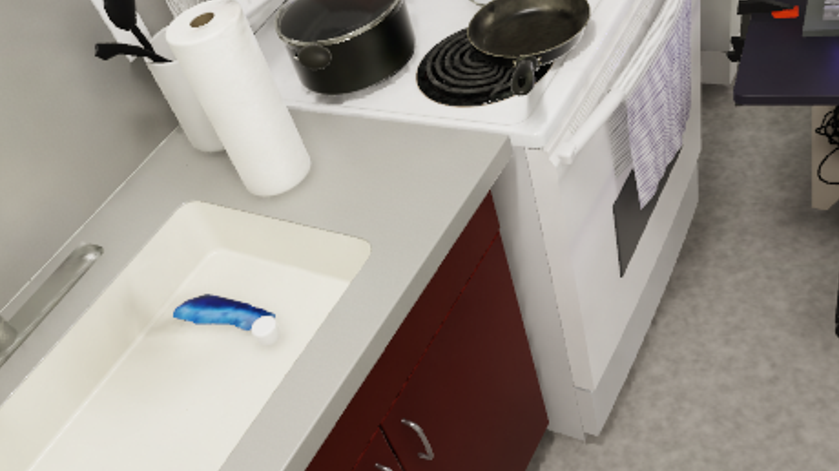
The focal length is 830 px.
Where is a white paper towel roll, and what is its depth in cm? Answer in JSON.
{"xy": [250, 136], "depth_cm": 120.8}
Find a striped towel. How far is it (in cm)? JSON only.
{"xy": [652, 103], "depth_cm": 139.4}
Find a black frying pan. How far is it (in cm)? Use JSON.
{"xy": [533, 39], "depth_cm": 135.3}
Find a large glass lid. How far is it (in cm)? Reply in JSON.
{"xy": [360, 6], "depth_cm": 133.5}
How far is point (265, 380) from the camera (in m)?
1.201
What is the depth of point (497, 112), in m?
1.281
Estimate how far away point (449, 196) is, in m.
1.176
